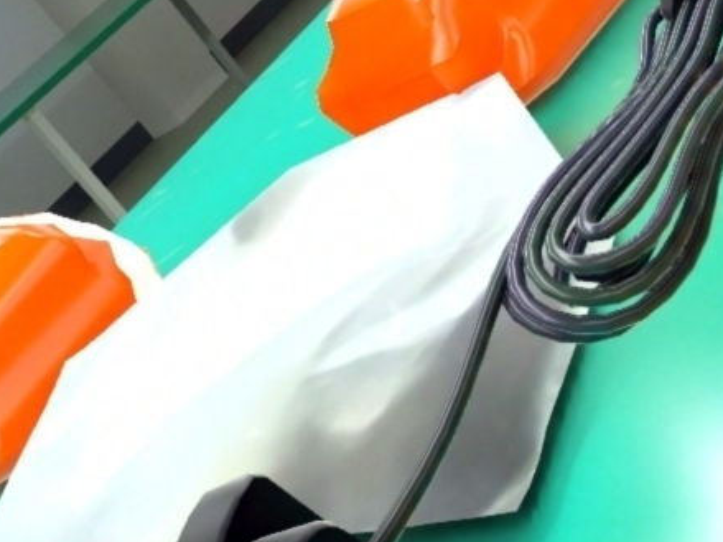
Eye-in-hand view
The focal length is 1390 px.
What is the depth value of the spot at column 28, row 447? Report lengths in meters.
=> 0.90m
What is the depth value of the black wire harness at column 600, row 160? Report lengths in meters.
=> 0.27m
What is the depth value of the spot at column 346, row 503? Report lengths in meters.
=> 0.61m
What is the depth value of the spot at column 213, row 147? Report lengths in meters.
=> 1.54m
